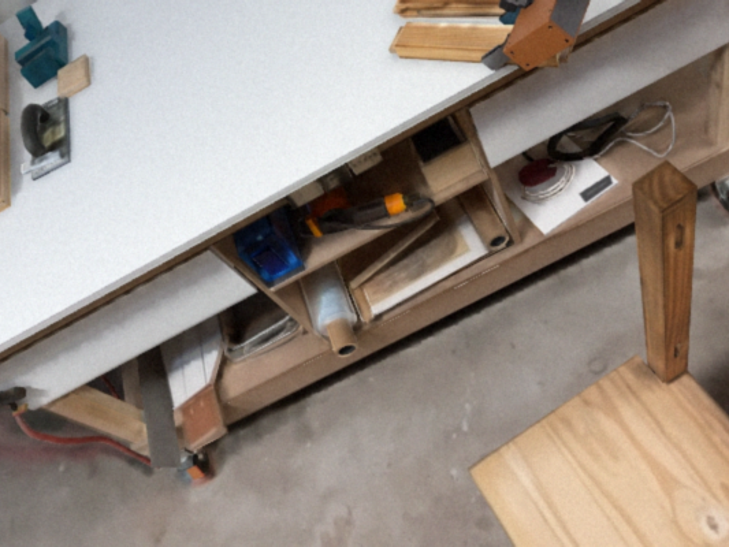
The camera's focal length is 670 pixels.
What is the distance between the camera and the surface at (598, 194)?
149.3 cm

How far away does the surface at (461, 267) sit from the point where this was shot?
151.9 cm

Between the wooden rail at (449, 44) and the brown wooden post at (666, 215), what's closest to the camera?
The brown wooden post

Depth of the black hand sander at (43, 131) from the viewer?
131.7 cm

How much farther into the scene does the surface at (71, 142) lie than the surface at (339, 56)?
17.3 cm

